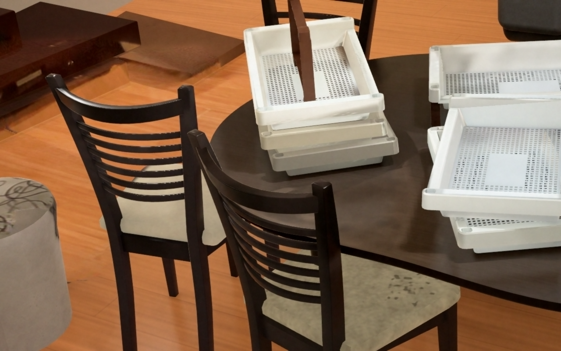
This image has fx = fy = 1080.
* **the chair at column 168, row 223 camera distance:** 3.0 m
* **point column 336, row 291 depth estimate:** 2.4 m
* **the white perforated tray at column 511, row 59 z-depth:** 2.9 m
* **foreground pick, point column 307, row 77 vs point column 131, row 307:** Point column 307, row 77
* **deeper object, point column 186, row 115 vs point column 127, row 204:** Point column 127, row 204
* **line length the white perforated tray at column 511, row 59 to point column 336, row 291:** 0.9 m
* **point column 187, row 214 range from camera:** 2.9 m
* **point column 425, row 288 depth value:** 2.6 m
